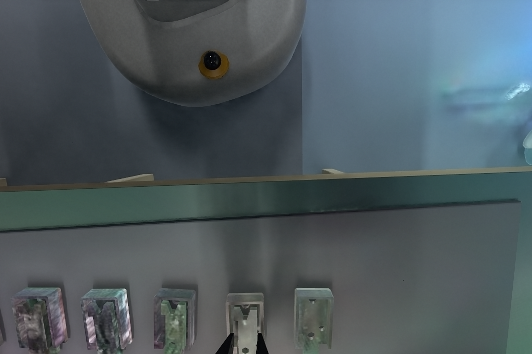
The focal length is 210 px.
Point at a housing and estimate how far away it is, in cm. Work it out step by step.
Position in the image: (324, 303)
Edges: (293, 320), (332, 321)
Size in the image = √((332 − 293)² + (321 − 320)²) = 39 px
Actual size ≈ 2.0 cm
Depth = focal length × actual size / size in the image = 210 × 2.0 / 39 = 10.8 cm
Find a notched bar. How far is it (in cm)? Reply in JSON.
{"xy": [180, 315], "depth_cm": 10.5}
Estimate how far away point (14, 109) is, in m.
0.78
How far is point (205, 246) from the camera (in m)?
0.11
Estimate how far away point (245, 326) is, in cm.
10.6
